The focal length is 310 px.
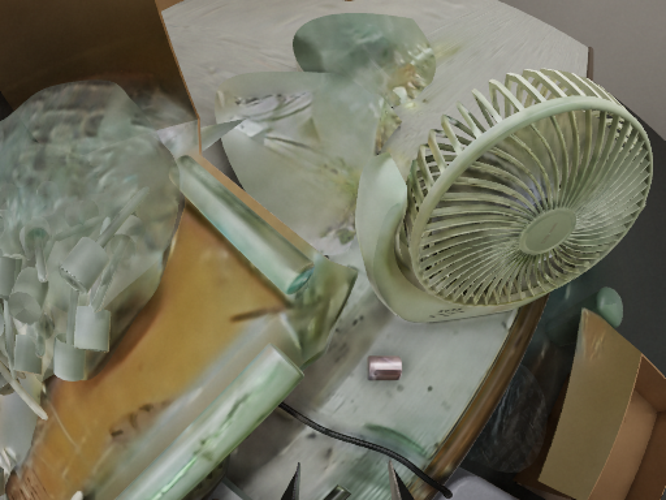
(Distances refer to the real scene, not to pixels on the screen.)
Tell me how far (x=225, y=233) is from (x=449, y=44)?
0.609m

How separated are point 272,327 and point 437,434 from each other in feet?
0.572

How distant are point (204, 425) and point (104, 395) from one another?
0.251ft

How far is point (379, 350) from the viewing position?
250mm

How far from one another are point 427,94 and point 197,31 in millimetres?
569

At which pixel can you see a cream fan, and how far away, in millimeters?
[544, 189], 139 millimeters

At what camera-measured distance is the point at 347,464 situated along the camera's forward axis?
8.11 inches

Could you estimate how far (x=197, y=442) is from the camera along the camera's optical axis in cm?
11.2

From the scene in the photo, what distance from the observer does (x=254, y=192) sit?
307mm

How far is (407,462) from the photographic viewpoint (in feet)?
0.628

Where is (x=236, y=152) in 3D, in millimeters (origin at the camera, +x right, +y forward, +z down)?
(-109, 324, -109)

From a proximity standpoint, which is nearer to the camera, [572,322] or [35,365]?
[35,365]

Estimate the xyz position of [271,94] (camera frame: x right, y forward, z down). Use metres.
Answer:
(-0.077, 0.348, -0.194)

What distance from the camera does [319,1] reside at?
621 mm

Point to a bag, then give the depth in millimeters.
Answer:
[368,46], 402 millimeters

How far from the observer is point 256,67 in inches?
17.86

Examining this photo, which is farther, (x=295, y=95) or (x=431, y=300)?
(x=295, y=95)

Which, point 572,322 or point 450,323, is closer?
point 450,323

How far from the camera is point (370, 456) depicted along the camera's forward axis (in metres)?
0.209

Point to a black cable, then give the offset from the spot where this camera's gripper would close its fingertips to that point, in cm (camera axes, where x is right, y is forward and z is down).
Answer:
[338, 435], offset (0.0, 10.8, 5.8)

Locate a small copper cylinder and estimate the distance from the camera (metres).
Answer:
(379, 373), 0.224 metres
